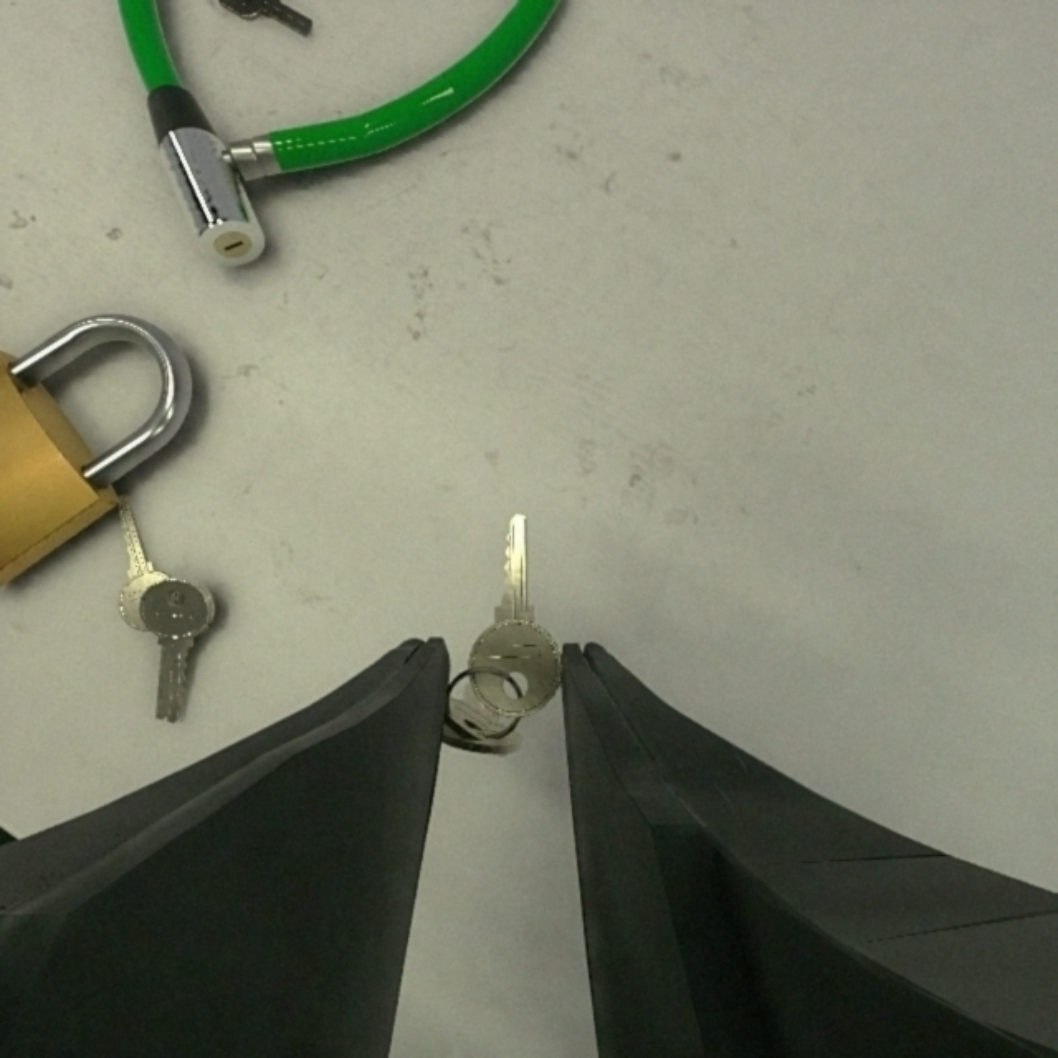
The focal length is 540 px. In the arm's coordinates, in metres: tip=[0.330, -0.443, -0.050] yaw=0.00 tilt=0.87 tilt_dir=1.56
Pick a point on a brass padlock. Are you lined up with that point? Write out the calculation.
Brass padlock: at (43, 503)
Where the gripper would land, going straight down: (504, 623)
Error right in the image ≈ -0.157 m
Error up in the image ≈ 0.036 m
Image right, in the arm's axes = (cos(yaw), sin(yaw)) = (cos(0.00), sin(0.00)) = (1.000, 0.000)
Image up, in the arm's axes = (-sin(yaw), cos(yaw)) = (0.000, 1.000)
Move = error right · image right + error up · image up = -0.157 · (1.000, 0.000) + 0.036 · (0.000, 1.000) = (-0.157, 0.036) m
Goal = tip + move = (0.330, -0.443) + (-0.157, 0.036) = (0.173, -0.407) m
Length of the move = √((-0.157)² + 0.036²) = 0.161 m
Lined up (within 0.02 m)? 0.161 ≥ 0.02, so no
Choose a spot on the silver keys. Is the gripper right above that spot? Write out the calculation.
Silver keys: at (152, 605)
Where the gripper would land, going straight down: (504, 623)
Error right in the image ≈ -0.121 m
Error up in the image ≈ 0.002 m
Image right, in the arm's axes = (cos(yaw), sin(yaw)) = (cos(0.00), sin(0.00)) = (1.000, 0.000)
Image up, in the arm's axes = (-sin(yaw), cos(yaw)) = (0.000, 1.000)
Move = error right · image right + error up · image up = -0.121 · (1.000, 0.000) + 0.002 · (0.000, 1.000) = (-0.121, 0.002) m
Goal = tip + move = (0.330, -0.443) + (-0.121, 0.002) = (0.209, -0.441) m
Length of the move = √((-0.121)² + 0.002²) = 0.121 m
Lined up (within 0.02 m)? 0.121 ≥ 0.02, so no
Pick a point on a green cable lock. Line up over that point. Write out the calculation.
Green cable lock: at (217, 197)
Where the gripper would land, going straight down: (504, 623)
Error right in the image ≈ -0.102 m
Error up in the image ≈ 0.143 m
Image right, in the arm's axes = (cos(yaw), sin(yaw)) = (cos(0.00), sin(0.00)) = (1.000, 0.000)
Image up, in the arm's axes = (-sin(yaw), cos(yaw)) = (0.000, 1.000)
Move = error right · image right + error up · image up = -0.102 · (1.000, 0.000) + 0.143 · (0.000, 1.000) = (-0.102, 0.143) m
Goal = tip + move = (0.330, -0.443) + (-0.102, 0.143) = (0.228, -0.300) m
Length of the move = √((-0.102)² + 0.143²) = 0.176 m
Lined up already (within 0.02 m)? 0.176 ≥ 0.02, so no
